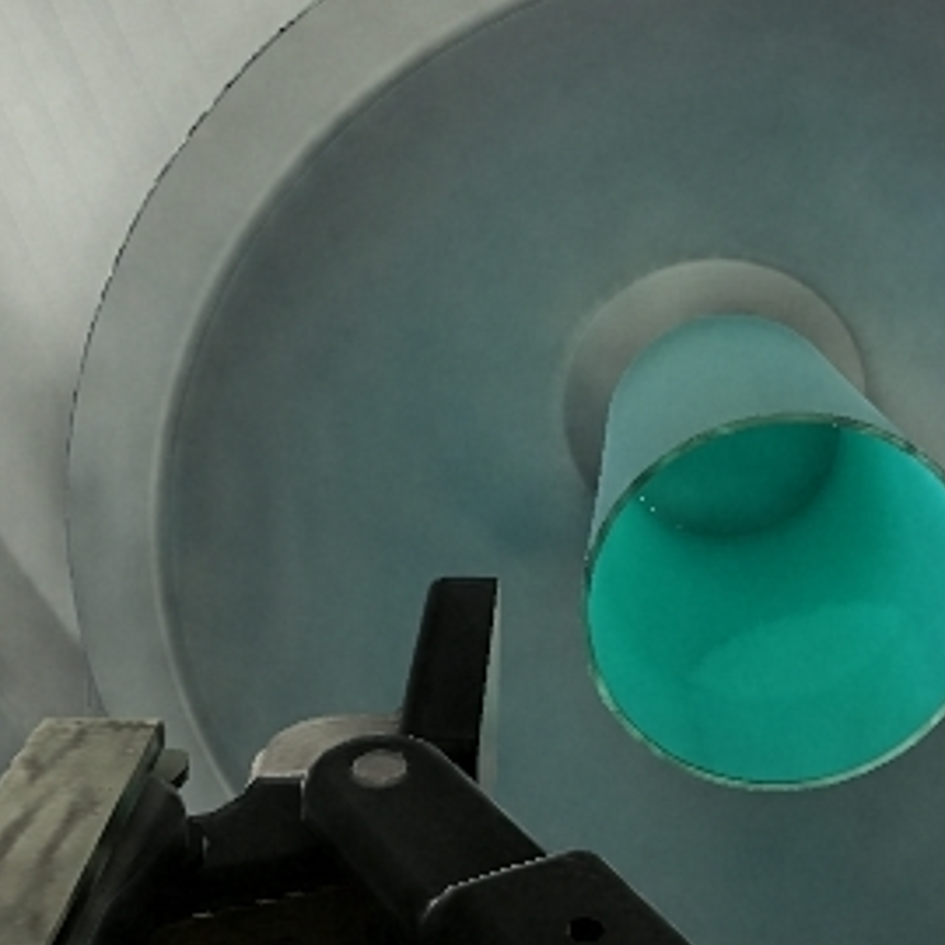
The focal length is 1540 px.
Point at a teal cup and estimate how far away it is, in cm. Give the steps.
Pixel: (803, 656)
Endpoints: (605, 430), (926, 733)
Apparent size = √((926 - 605)² + (733 - 430)²) = 441 px
True size ≈ 5.9 cm
Distance = focal length × true size / apparent size = 1540 × 5.9 / 441 = 20.6 cm
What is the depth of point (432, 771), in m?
0.119
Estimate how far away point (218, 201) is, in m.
0.167
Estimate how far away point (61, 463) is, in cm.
18.1
